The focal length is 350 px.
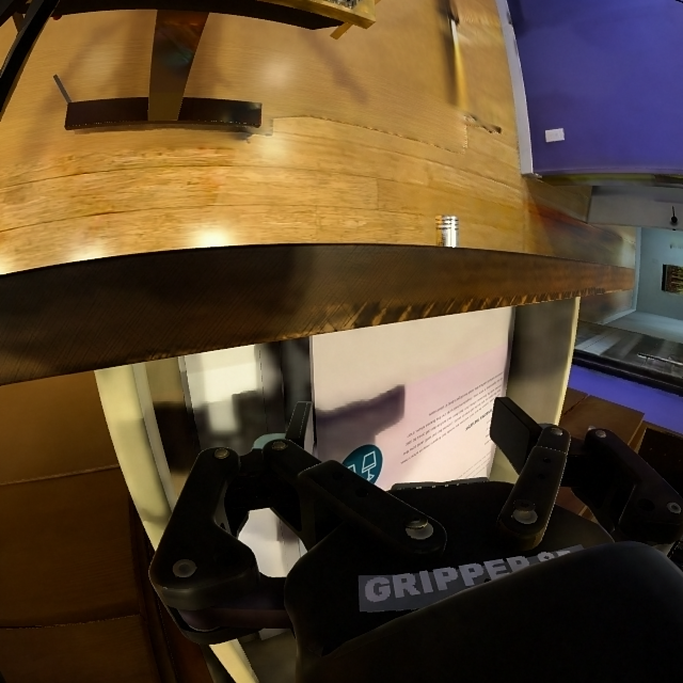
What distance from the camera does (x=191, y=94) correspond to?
2.800ft

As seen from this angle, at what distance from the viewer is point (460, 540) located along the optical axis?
0.066 meters

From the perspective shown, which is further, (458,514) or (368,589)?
(458,514)

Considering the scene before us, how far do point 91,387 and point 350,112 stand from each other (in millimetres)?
1280

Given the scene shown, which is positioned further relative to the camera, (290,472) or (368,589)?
(290,472)

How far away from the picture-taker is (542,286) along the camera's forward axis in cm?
10.4

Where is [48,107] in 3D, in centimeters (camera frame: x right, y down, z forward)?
(-90.4, -72.3, 61.3)

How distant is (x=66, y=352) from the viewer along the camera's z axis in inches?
1.55

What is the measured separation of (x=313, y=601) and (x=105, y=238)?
43.98 inches

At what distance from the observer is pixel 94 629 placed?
14.2 cm

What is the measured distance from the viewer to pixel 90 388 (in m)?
0.576

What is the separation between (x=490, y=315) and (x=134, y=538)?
382mm

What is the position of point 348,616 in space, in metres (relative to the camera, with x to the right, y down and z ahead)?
(0.001, 0.050, 0.049)

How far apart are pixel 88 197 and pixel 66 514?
3.065ft

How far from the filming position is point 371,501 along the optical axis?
7.5 centimetres

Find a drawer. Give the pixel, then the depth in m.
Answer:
[79, 303], 0.039 m

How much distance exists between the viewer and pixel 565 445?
0.317 feet

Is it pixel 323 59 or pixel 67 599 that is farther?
pixel 323 59
